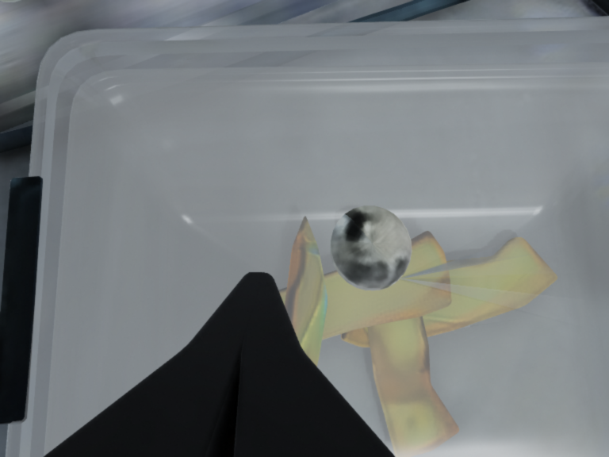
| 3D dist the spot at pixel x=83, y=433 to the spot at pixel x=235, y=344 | 1.0 inches |
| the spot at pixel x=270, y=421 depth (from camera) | 2.8 inches |
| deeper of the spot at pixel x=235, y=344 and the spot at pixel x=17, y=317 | the spot at pixel x=17, y=317 |
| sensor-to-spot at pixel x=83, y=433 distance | 2.8 inches |
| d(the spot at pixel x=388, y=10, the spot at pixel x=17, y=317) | 7.1 inches |
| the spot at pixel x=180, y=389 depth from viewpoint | 3.1 inches |
